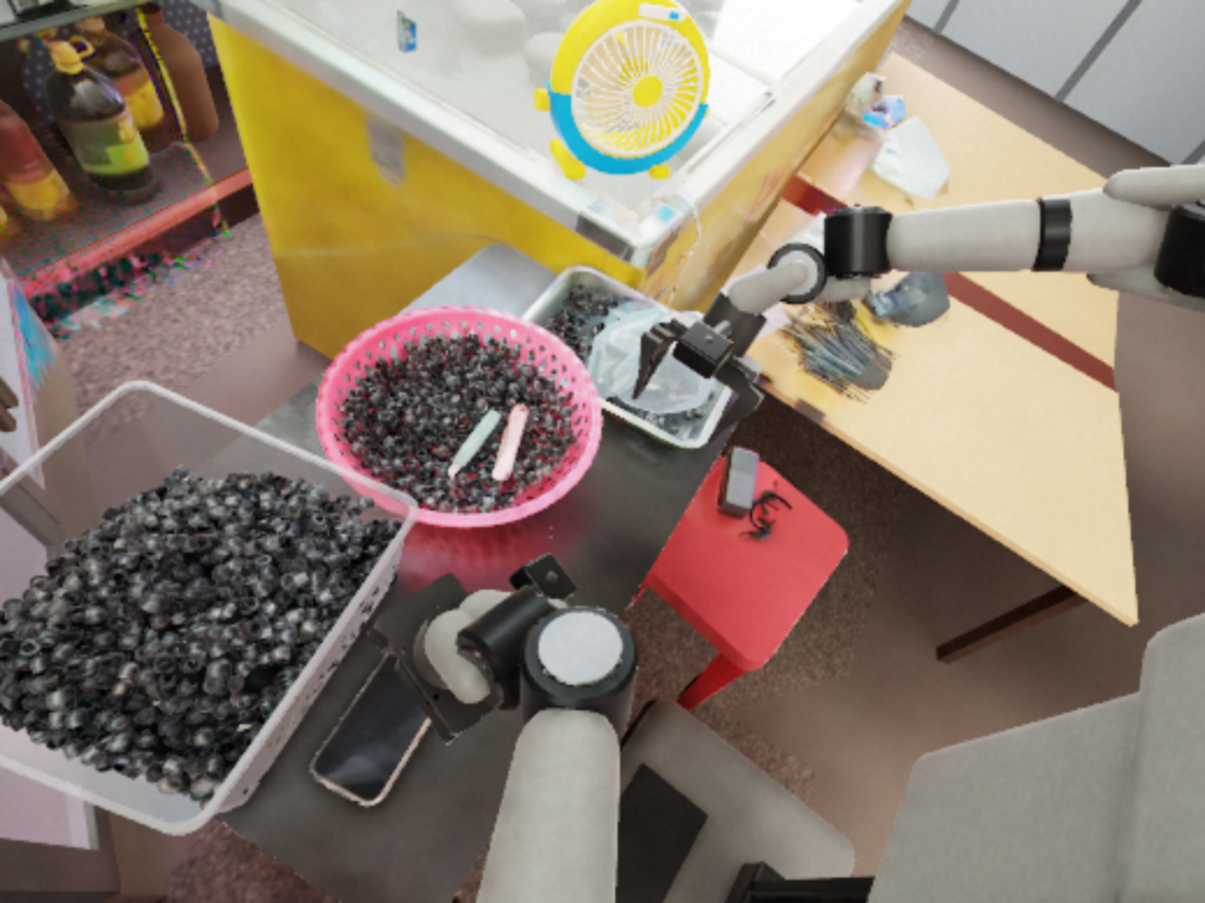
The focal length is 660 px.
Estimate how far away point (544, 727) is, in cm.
32.4
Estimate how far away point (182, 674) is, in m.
0.53
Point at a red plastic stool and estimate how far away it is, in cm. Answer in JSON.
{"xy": [737, 607], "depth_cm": 112.2}
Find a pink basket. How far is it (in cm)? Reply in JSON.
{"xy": [433, 314], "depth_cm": 82.6}
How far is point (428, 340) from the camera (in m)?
0.83
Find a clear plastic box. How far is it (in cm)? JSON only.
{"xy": [56, 511], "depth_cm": 60.1}
